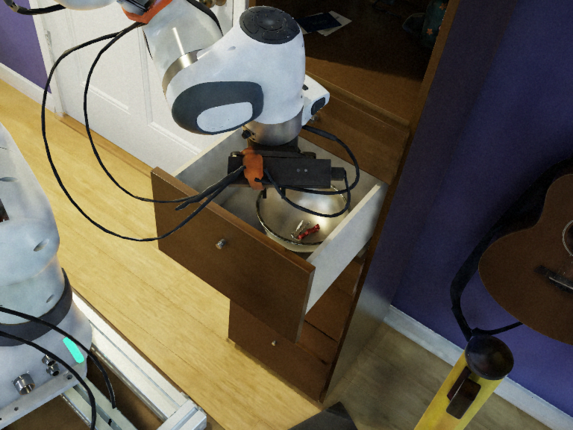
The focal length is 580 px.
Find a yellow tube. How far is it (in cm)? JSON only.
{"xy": [491, 354], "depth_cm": 78.0}
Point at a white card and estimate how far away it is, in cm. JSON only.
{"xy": [343, 21], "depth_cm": 118.0}
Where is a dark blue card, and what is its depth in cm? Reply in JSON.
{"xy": [324, 23], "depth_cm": 116.2}
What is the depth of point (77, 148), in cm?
244.8
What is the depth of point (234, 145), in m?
1.189
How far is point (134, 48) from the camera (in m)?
1.989
